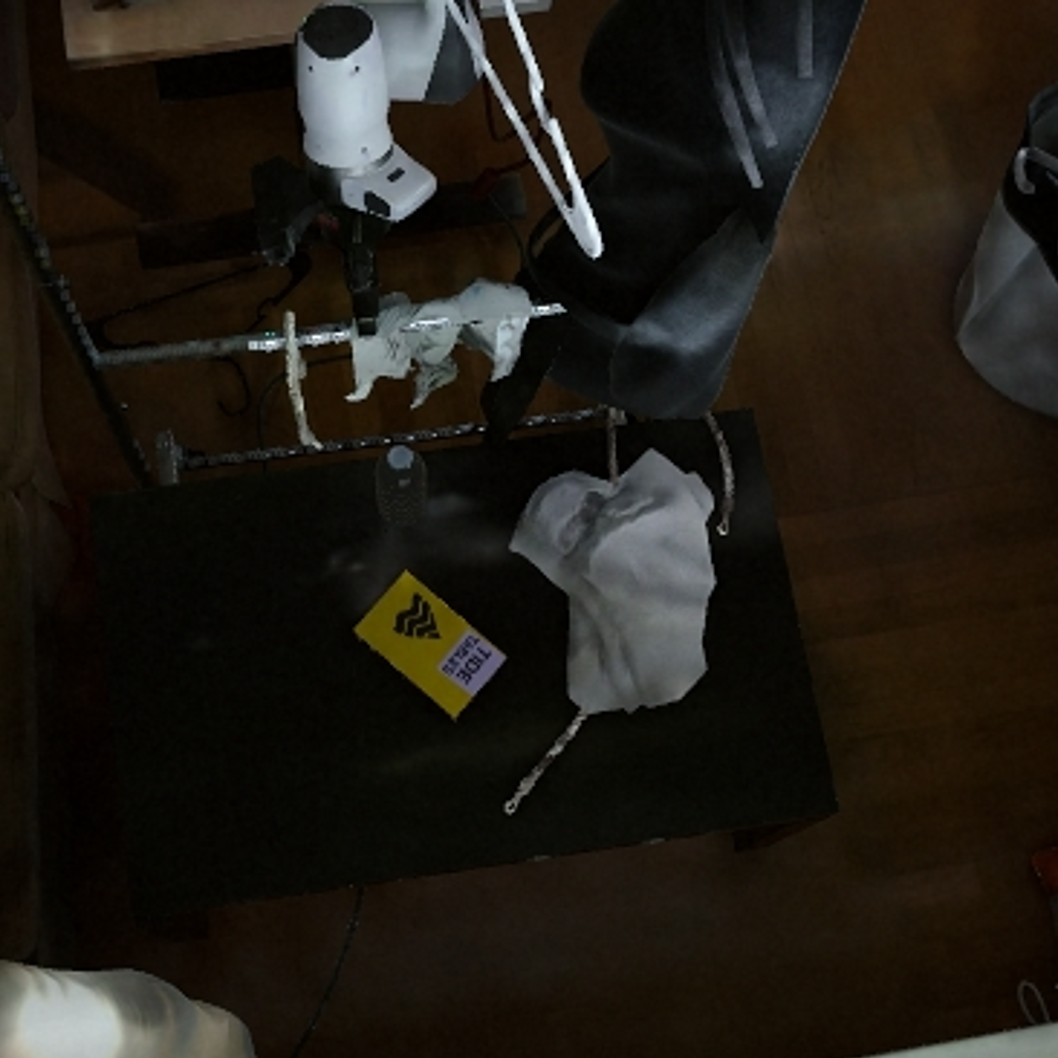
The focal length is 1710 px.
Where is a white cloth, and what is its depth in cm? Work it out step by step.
Location: (643, 576)
Opposite edges: (599, 480), (661, 704)
Size in pixels = √((661 - 599)² + (704 - 480)²) = 232 px
Actual size ≈ 30.9 cm
Distance = focal length × actual size / size in pixels = 1710 × 30.9 / 232 = 227.8 cm
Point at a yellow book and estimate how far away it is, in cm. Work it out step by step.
Location: (449, 683)
Opposite edges: (378, 601), (482, 690)
Size in pixels = √((482 - 378)² + (690 - 601)²) = 137 px
Actual size ≈ 17.7 cm
Distance = focal length × actual size / size in pixels = 1710 × 17.7 / 137 = 220.9 cm
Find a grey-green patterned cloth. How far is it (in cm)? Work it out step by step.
Location: (377, 359)
Opposite edges: (353, 359), (525, 328)
Size in pixels = √((525 - 353)² + (359 - 328)²) = 175 px
Actual size ≈ 19.6 cm
Distance = focal length × actual size / size in pixels = 1710 × 19.6 / 175 = 191.5 cm
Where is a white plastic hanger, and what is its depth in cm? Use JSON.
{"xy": [573, 215], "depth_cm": 130.9}
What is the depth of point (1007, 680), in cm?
270.2
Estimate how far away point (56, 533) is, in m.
2.591
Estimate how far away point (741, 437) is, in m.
2.314
